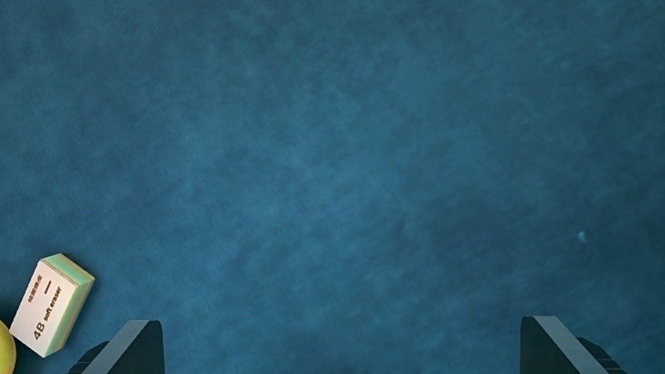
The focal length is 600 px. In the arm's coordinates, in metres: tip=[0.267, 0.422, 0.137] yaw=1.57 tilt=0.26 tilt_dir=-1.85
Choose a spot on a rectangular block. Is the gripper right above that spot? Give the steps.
Rectangular block: pixel (49, 313)
Going straight down, the gripper lands at: (402, 255)
Offset right in the picture ≈ -0.169 m
Offset up in the picture ≈ -0.032 m
Picture right, in the arm's axes = (cos(yaw), sin(yaw)) = (cos(1.57), sin(1.57)) = (0.001, 1.000)
Picture up, in the arm's axes = (-sin(yaw), cos(yaw)) = (-1.000, 0.001)
Move = offset right × picture right + offset up × picture up = -0.169 × (0.001, 1.000) + (-0.032) × (-1.000, 0.001) = (0.032, -0.169) m
Goal = tip + move = (0.267, 0.422) + (0.032, -0.169) = (0.299, 0.253) m
Length of the move = √(0.032² + (-0.169)²) = 0.172 m
Lined up (within 0.02 m)? 0.172 ≥ 0.02, so no
